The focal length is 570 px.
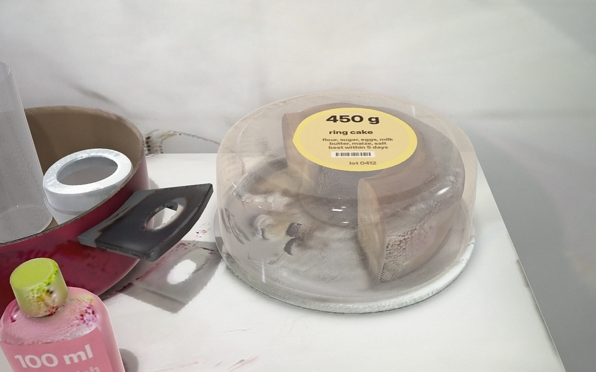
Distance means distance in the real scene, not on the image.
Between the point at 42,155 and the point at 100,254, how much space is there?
163 millimetres

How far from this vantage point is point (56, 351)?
0.271 meters

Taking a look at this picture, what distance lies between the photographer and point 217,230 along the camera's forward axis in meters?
0.441

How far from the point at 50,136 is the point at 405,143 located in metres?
0.294

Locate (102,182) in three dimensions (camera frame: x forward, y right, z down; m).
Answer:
(0.402, -0.137, -0.002)

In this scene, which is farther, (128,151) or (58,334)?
(128,151)

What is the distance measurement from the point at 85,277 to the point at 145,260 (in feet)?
0.239

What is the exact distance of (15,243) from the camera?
0.330 metres

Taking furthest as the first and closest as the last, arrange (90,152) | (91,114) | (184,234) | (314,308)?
(91,114) > (90,152) > (314,308) > (184,234)

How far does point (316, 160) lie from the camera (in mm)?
391

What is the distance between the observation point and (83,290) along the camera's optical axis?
0.932 feet

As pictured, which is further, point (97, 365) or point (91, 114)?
point (91, 114)

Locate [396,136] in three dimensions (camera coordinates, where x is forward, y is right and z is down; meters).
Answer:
(0.415, 0.072, -0.036)

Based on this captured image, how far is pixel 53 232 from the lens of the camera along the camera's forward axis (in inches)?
13.34

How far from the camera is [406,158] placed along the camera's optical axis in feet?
1.279

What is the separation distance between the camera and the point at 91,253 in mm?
367

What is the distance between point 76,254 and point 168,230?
68 millimetres

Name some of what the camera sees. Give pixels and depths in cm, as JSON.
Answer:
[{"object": "white ring", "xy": [57, 197], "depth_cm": 39.8}, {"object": "clear round container", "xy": [336, 308], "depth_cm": 37.6}]
